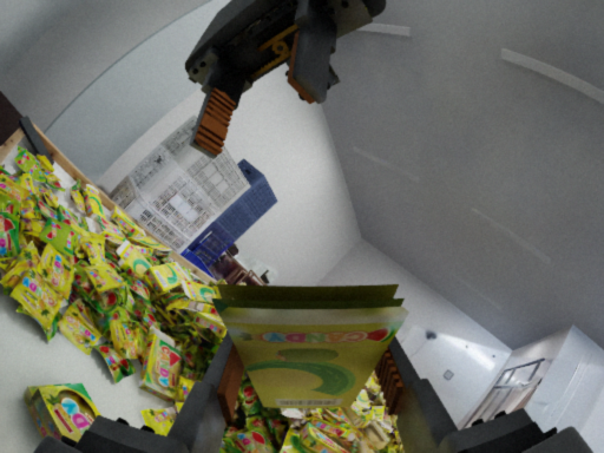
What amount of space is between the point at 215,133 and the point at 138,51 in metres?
1.75

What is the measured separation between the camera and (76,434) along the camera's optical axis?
0.12 m

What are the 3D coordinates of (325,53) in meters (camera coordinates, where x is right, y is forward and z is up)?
(0.010, 0.100, 0.073)

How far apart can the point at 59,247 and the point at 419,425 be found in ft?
1.47

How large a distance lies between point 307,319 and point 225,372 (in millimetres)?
39

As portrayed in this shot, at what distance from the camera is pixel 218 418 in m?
0.07

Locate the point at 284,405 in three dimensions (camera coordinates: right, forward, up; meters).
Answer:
(-0.010, 0.143, -0.108)

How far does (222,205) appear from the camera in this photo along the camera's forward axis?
1.95 m

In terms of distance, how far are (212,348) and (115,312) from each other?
0.20 metres

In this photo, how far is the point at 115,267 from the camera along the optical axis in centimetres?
42.8

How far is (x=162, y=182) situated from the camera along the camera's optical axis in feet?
4.80

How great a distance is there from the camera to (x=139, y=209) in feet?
4.75

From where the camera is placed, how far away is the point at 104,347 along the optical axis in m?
0.28

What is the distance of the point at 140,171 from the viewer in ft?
5.01

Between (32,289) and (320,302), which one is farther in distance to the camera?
(32,289)

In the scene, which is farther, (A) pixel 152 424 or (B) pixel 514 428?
(A) pixel 152 424

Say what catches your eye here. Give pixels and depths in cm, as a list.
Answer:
- green candy packet [57, 231]: 29.5 cm
- white crate [186, 201]: 169.1 cm
- green sachet [117, 368]: 27.4 cm

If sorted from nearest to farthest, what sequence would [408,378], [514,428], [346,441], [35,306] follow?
[514,428] < [408,378] < [35,306] < [346,441]
